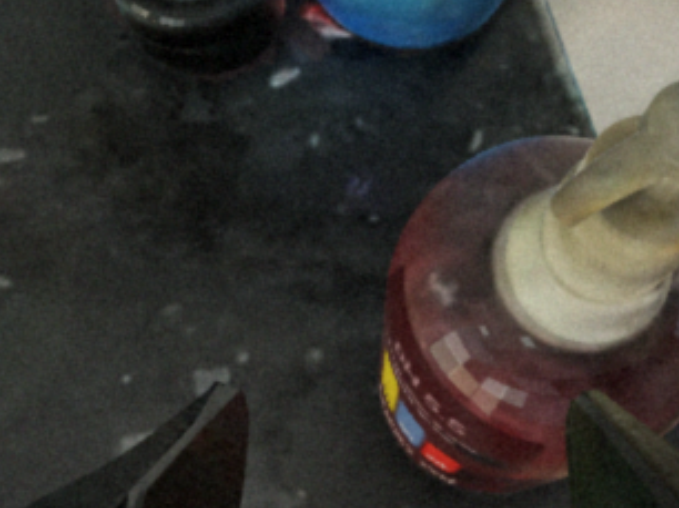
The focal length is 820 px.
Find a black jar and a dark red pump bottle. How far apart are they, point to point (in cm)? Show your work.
Black jar: at (249, 5), depth: about 36.1 cm
Dark red pump bottle: at (593, 249), depth: about 17.2 cm
Gap across the image: about 16.7 cm
Depth gap = 36.1 - 17.2 = 18.9 cm
Straight-line distance = sqrt(gap across the image^2 + depth gap^2) = sqrt(16.7^2 + 18.9^2) = 25.2 cm
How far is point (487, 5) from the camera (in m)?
0.39
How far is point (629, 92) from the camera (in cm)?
81.6
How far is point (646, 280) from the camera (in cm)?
17.6
